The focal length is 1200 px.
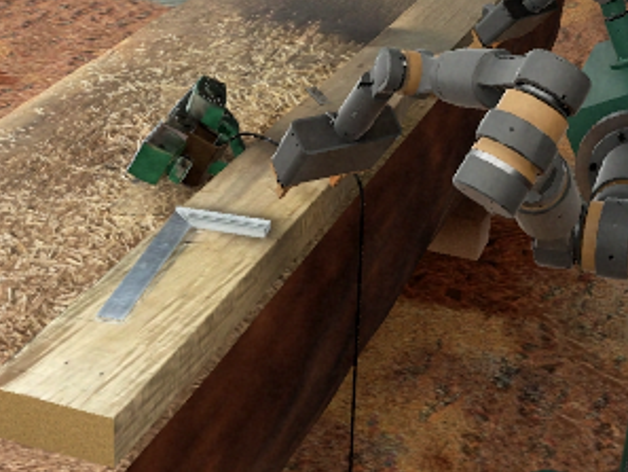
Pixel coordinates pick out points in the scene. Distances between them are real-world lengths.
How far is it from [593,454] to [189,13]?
1.423 m

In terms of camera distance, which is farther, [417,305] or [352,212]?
[417,305]

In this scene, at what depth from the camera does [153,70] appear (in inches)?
101.80

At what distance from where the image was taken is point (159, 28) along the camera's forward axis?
2.825m

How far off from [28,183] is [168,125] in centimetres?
26.8

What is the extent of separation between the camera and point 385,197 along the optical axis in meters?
2.223

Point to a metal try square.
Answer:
(159, 252)

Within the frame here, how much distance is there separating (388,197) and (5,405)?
3.138 feet

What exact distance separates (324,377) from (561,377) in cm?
113.0

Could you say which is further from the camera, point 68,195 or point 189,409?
point 68,195

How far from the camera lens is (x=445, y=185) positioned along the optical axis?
8.581ft

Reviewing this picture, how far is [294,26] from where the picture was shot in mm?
2864

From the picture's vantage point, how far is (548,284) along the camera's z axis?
3460 mm

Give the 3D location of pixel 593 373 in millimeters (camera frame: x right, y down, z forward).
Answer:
(719, 355, 3073)

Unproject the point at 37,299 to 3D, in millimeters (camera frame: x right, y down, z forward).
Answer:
(-400, 92, 1776)

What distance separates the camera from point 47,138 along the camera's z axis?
226.6 cm

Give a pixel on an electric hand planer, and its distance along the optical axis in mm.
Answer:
(204, 136), 2095 mm

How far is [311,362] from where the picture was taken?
78.03 inches

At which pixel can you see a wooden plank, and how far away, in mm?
(115, 388), 1467 mm

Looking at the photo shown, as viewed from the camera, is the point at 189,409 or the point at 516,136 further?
the point at 189,409
